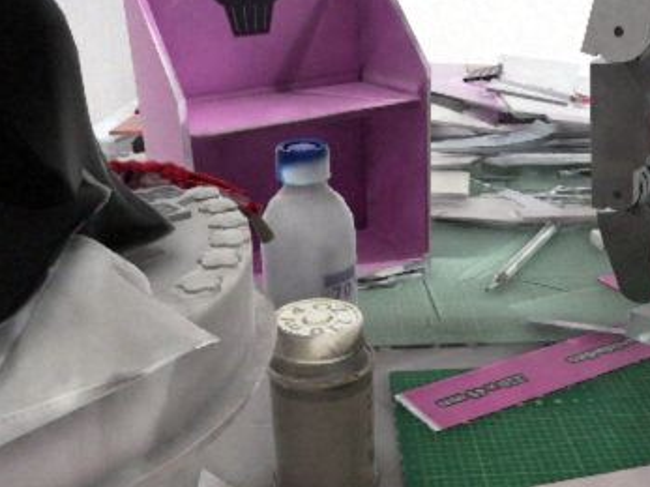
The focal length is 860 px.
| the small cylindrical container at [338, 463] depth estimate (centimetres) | 41.1 |
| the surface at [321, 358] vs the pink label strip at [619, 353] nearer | surface at [321, 358] |
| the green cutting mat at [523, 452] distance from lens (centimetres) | 45.1 |
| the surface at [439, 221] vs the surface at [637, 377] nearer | surface at [637, 377] |
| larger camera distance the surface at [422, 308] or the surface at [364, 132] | surface at [364, 132] |
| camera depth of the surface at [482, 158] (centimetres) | 91.9 |
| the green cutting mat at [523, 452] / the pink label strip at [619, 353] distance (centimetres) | 13.1 |
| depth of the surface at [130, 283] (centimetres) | 24.0 |
